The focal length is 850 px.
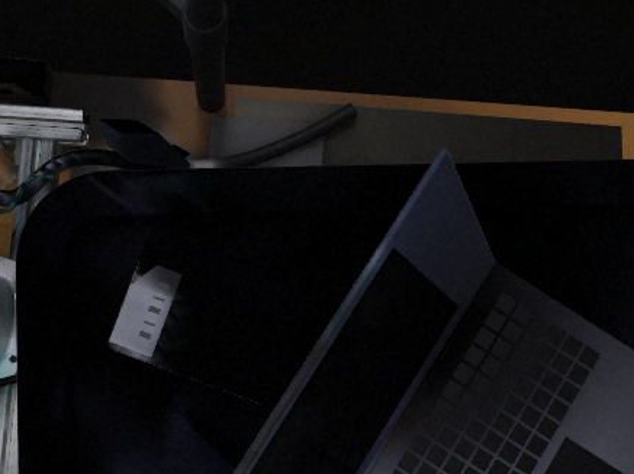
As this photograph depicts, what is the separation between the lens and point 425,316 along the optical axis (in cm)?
72.4

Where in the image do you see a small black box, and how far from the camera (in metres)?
(254, 315), 0.741 metres

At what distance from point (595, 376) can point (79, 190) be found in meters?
0.502

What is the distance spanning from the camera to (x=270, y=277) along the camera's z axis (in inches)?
29.34

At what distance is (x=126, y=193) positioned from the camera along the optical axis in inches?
30.33

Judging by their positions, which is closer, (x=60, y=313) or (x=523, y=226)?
(x=60, y=313)

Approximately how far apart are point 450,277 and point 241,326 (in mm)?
184

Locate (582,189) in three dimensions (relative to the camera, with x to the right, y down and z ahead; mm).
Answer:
(246, -44, 814)

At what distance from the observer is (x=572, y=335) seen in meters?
0.803

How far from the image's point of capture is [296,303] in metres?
0.746

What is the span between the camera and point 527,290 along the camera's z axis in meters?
0.806

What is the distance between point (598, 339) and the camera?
0.805 m

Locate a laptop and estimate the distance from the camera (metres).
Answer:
(479, 405), 0.784 metres

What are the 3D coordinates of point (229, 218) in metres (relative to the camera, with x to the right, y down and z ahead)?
(-0.081, -0.017, 0.789)

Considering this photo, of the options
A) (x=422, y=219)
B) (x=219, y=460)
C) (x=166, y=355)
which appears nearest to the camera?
(x=422, y=219)

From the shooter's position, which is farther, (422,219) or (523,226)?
(523,226)

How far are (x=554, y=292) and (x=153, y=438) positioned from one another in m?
0.402

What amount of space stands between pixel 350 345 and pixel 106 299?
26.7cm

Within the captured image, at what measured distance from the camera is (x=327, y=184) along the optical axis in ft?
2.591
